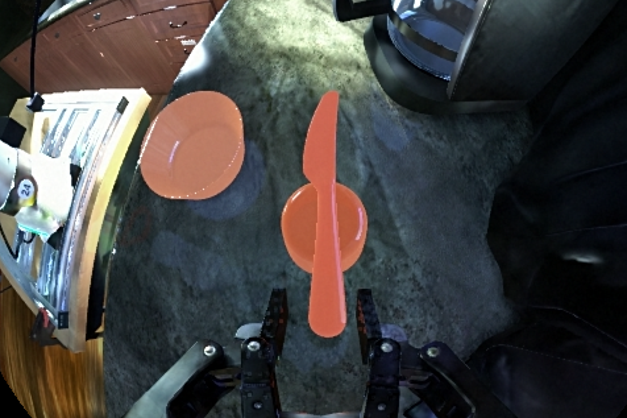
**Question:** I'd like the distance from the camera to the orange cup at column 294, row 219.
**Answer:** 16.4 centimeters

**Question:** fingertips to the orange bowl at column 192, row 144, forward component along the gripper's pointing direction only?
**Answer:** 16.5 centimeters

**Question:** What's the approach-axis offset to the orange knife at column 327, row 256 from the fingertips?
**Answer:** 2.0 centimeters

